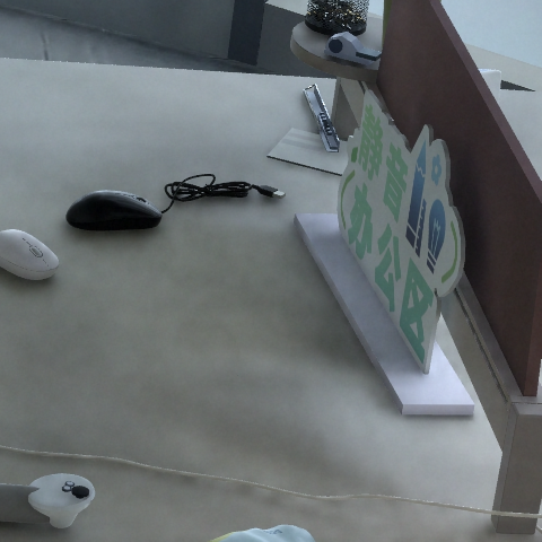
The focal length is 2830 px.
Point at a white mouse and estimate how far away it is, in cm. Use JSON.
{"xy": [28, 248], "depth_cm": 318.6}
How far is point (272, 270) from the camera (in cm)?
327.5
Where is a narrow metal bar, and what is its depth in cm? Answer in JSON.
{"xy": [333, 143], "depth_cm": 362.2}
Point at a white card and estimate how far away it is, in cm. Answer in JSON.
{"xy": [309, 148], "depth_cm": 361.7}
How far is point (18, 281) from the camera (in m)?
3.172
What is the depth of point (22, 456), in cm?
281.0
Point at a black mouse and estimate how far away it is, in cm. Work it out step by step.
Pixel: (142, 210)
Opposite edges: (66, 212), (157, 208)
Size in pixels = √((157 - 66)² + (212 - 208)²) = 91 px
True size ≈ 11.0 cm
Depth = focal length × true size / size in pixels = 2830 × 11.0 / 91 = 342.1 cm
